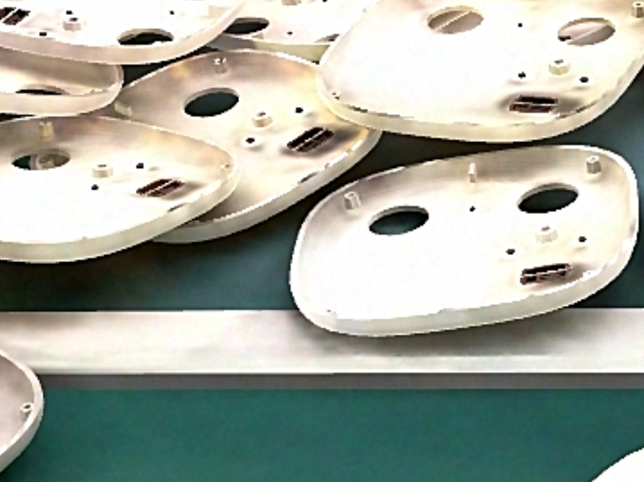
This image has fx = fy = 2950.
**Question:** Need depth of the surface at <278, 468> from the camera.
**Answer:** 0.818 m

**Question:** I want to know how far the surface at <252, 79> is from the surface at <384, 25>.
**Answer:** 0.050 m

**Question:** Does the surface at <384, 25> lie beyond 1.5 m of the camera?
**Answer:** No

**Question:** the camera and the surface at <252, 79> more than 2 m apart?
**Answer:** No

**Question:** Camera distance of the surface at <384, 18>?
**Answer:** 1.020 m

